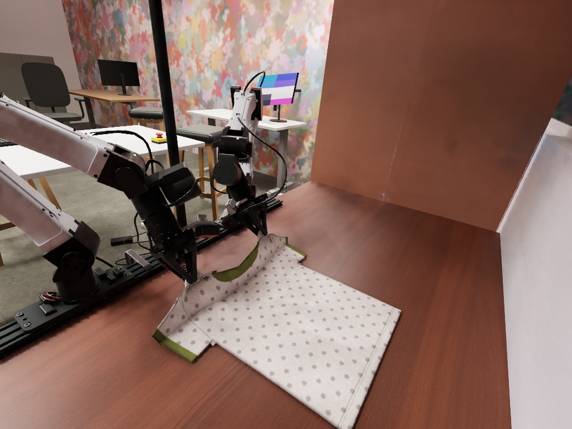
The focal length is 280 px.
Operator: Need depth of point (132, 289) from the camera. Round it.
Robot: 25 in.
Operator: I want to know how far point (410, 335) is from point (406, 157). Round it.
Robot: 30 in.
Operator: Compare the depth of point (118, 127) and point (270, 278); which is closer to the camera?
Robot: Point (270, 278).
